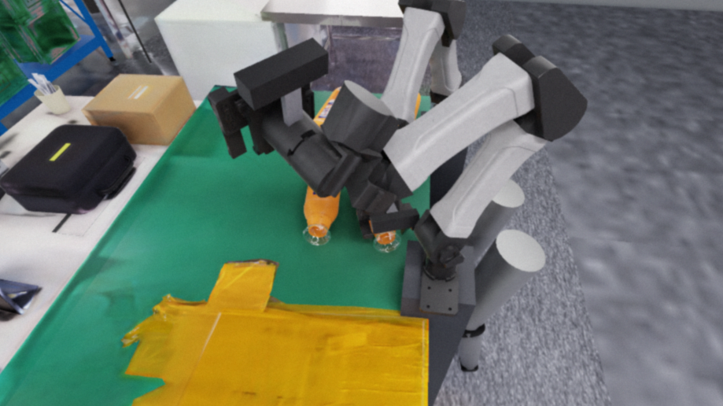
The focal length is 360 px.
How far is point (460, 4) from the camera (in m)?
0.631
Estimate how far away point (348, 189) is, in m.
0.436
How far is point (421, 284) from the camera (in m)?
0.702
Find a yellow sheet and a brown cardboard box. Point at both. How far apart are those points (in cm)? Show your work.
Yellow sheet: at (277, 383), depth ≈ 65.7 cm
Brown cardboard box: at (129, 108), depth ≈ 103.3 cm
Difference in the image plane ≈ 83.8 cm
Depth difference = 103.3 − 65.7 = 37.6 cm
Total distance = √(difference in the image plane² + depth difference²) = √(83.8² + 37.6²) = 91.8 cm
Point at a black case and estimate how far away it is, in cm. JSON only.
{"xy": [71, 154], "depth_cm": 93.4}
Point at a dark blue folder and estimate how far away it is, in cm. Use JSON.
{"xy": [12, 296], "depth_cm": 77.5}
